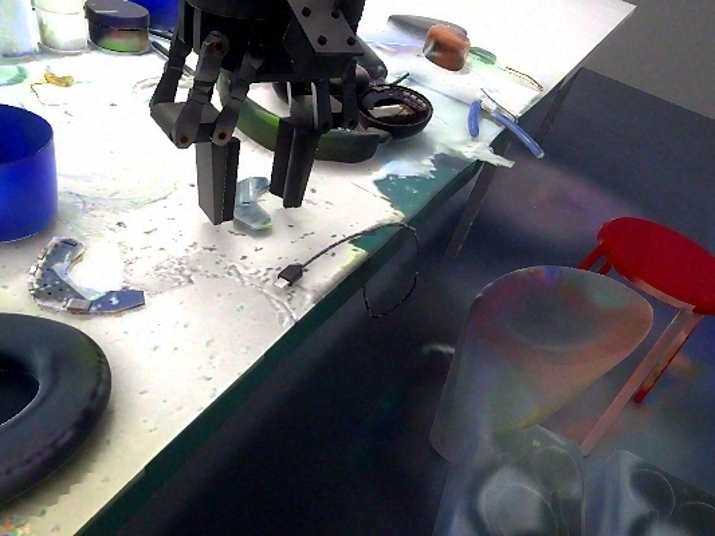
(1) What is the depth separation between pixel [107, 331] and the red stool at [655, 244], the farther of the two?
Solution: about 0.838 m
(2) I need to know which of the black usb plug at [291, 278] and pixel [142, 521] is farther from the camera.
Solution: pixel [142, 521]
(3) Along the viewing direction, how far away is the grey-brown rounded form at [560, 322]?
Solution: about 0.902 m
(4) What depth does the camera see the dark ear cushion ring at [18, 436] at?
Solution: about 0.169 m
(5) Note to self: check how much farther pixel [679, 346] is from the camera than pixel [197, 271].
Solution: about 0.913 m
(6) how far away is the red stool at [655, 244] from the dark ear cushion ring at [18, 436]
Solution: about 1.193 m
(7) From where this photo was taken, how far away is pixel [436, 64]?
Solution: about 0.694 m
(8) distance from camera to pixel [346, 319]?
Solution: about 1.316 m
